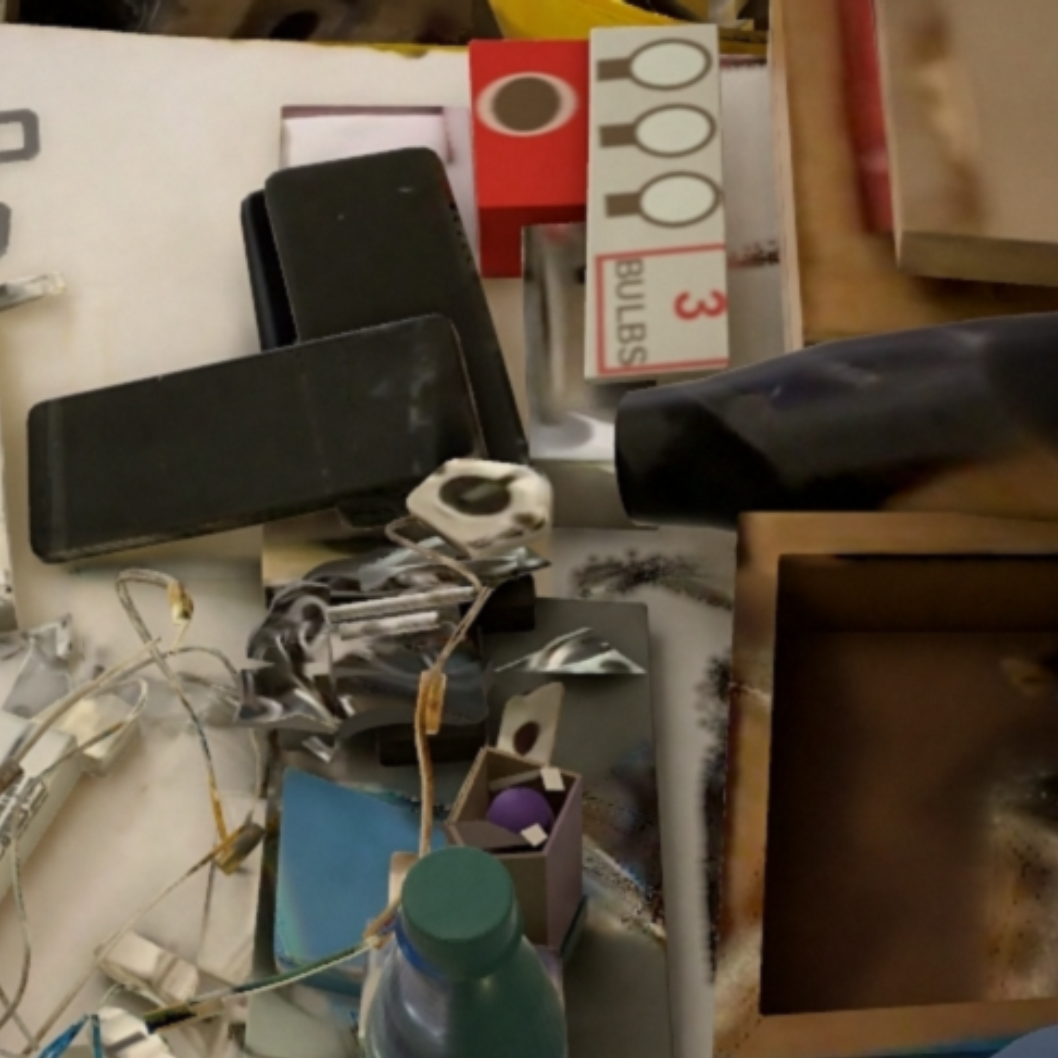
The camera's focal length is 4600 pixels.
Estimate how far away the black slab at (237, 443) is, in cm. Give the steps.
True size ≈ 16.6 cm
Endpoints: (28, 490), (471, 391)
Apparent size = √((471 - 28)² + (490 - 391)²) = 454 px
Depth = focal length × true size / apparent size = 4600 × 16.6 / 454 = 168.2 cm
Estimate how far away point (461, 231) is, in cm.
166.3
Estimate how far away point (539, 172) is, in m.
1.68
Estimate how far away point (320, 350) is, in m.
1.63
